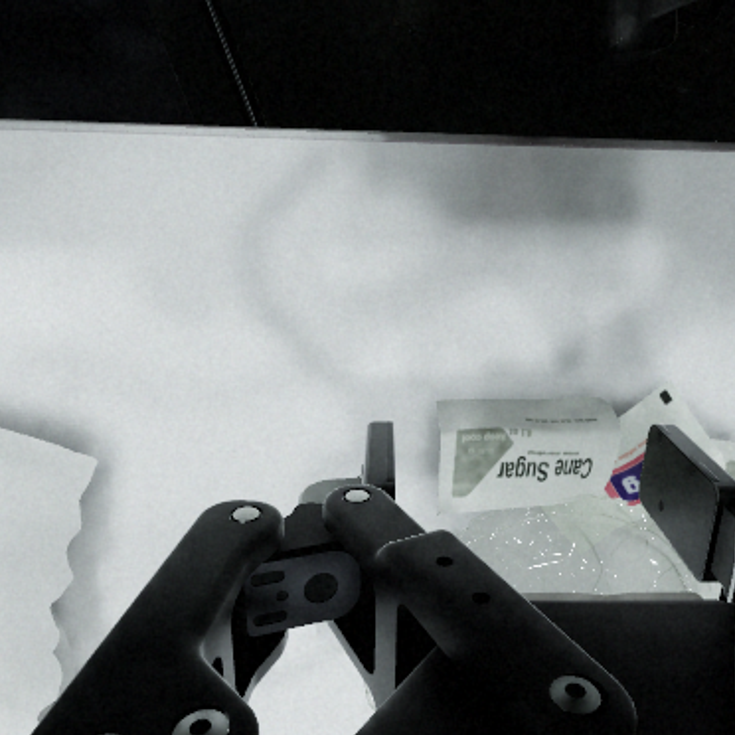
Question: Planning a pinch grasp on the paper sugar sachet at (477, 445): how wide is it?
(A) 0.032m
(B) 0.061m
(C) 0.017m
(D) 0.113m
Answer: A

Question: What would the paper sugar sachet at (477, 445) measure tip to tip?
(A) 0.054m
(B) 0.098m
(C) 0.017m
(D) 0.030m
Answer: A

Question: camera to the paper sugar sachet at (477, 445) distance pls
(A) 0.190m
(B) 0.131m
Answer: A

